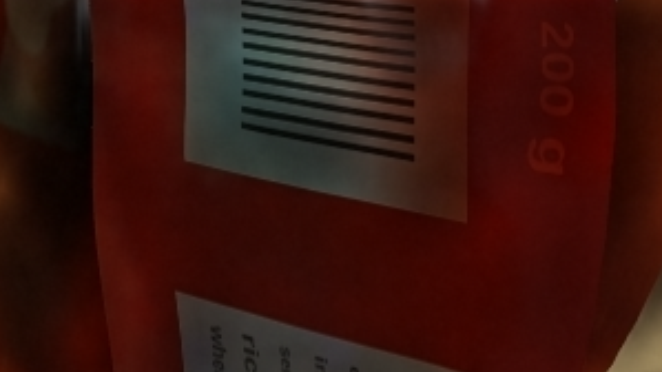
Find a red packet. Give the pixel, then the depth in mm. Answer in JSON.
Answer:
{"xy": [355, 311], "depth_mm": 205}

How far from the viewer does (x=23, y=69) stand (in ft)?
0.73

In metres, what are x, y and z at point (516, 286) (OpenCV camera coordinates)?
(0.024, 0.013, 0.203)

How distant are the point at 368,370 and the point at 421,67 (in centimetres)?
4.2

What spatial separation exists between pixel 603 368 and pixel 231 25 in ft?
0.27

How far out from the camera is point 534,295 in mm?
204

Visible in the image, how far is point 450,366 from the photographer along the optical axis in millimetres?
206

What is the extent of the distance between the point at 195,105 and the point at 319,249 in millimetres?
24

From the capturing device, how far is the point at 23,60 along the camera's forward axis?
223mm

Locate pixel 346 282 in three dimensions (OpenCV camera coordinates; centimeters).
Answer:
(0.2, 1.3, 20.4)

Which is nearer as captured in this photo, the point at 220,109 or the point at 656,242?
the point at 220,109

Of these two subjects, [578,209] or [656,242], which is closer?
[578,209]

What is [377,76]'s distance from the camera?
0.20m

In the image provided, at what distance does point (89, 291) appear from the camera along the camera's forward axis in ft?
0.73

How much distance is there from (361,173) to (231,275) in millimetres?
24

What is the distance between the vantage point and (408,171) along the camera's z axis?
0.651 feet

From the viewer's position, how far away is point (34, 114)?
0.732 ft
